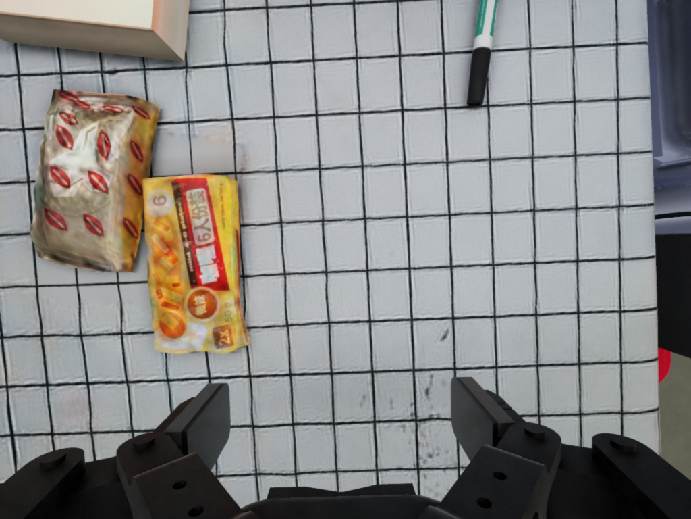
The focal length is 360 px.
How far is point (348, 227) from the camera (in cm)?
32.3
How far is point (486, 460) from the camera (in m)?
0.074
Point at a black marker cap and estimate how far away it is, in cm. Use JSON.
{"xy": [481, 74], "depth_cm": 29.9}
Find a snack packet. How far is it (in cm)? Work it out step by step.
Pixel: (88, 183)
Endpoints: (78, 268), (105, 93)
Size in pixels = sqrt((105 - 78)^2 + (268 - 93)^2) = 177 px
Physical size: about 15.5 cm
Depth = focal length * physical size / size in pixels = 360 * 15.5 / 177 = 31.5 cm
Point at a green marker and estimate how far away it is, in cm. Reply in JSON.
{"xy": [484, 19], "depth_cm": 29.8}
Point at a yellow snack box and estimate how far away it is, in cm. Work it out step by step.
Pixel: (180, 251)
Endpoints: (187, 175), (202, 351)
Size in pixels = sqrt((202 - 187)^2 + (351 - 175)^2) = 177 px
Physical size: about 15.4 cm
Depth = focal length * physical size / size in pixels = 360 * 15.4 / 177 = 31.3 cm
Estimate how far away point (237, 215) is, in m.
0.318
